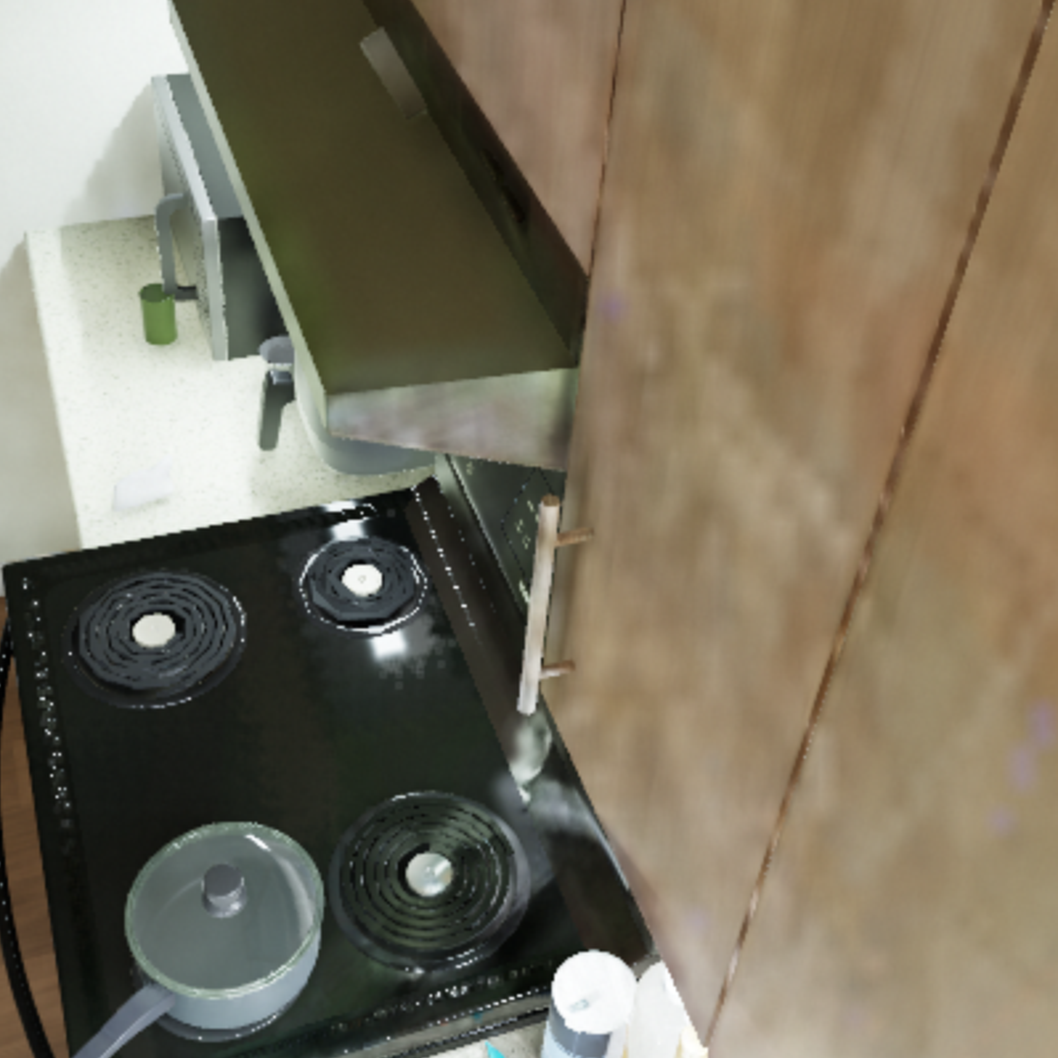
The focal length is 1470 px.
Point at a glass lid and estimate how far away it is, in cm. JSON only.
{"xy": [205, 924], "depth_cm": 141.3}
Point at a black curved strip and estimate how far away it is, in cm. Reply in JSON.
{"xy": [25, 1008], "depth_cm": 150.8}
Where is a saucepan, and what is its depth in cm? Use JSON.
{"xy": [163, 1000], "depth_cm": 138.3}
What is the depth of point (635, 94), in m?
0.765
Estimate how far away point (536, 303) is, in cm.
96.7
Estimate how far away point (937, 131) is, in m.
0.524
